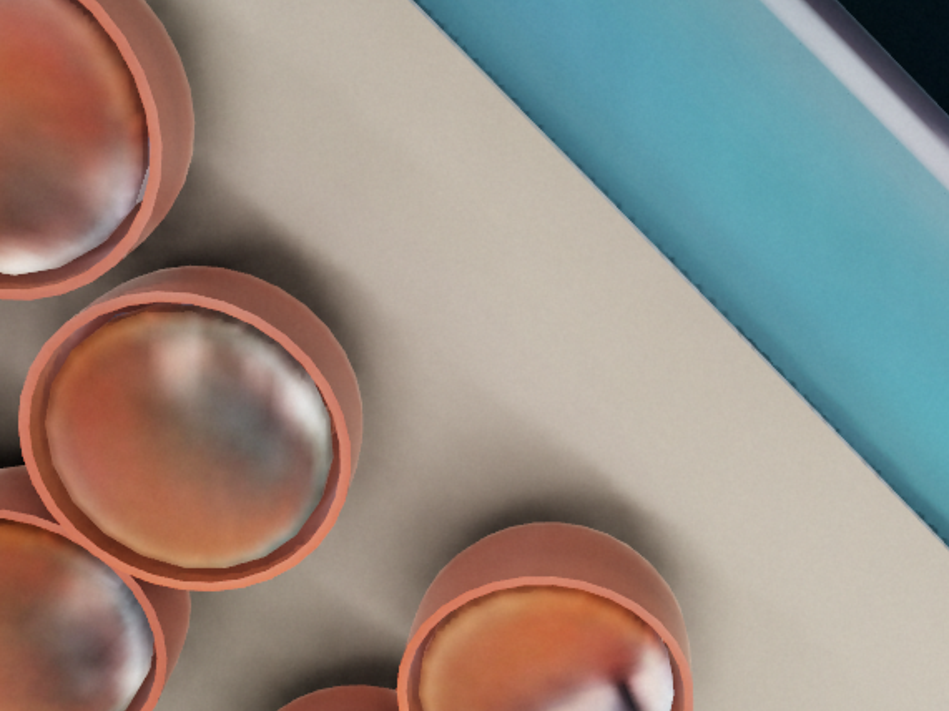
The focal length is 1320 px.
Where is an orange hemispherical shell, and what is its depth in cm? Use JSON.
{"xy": [550, 638], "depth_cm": 24.3}
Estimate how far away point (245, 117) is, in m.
0.236
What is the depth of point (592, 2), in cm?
23.0
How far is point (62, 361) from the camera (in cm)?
23.1
